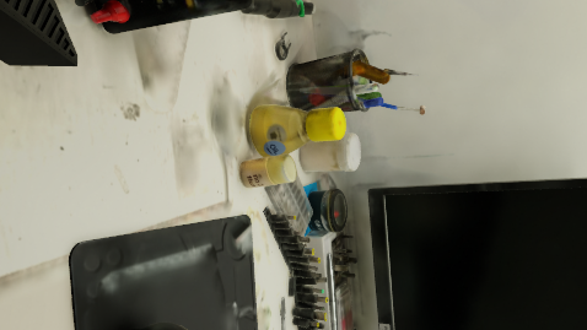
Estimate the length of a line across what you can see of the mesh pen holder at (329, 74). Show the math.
Actual size ≈ 8.7 cm
Edges: (354, 111), (357, 47)
Size in the image = √((357 − 354)² + (111 − 47)²) = 64 px
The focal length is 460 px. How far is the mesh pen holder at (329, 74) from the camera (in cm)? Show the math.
Distance = focal length × actual size / size in the image = 460 × 8.7 / 64 = 62.5 cm
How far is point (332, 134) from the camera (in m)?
0.55
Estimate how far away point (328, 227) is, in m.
0.71
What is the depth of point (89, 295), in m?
0.38
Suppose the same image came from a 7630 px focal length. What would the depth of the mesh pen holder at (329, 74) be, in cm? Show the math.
Distance = focal length × actual size / size in the image = 7630 × 8.7 / 64 = 1037.2 cm
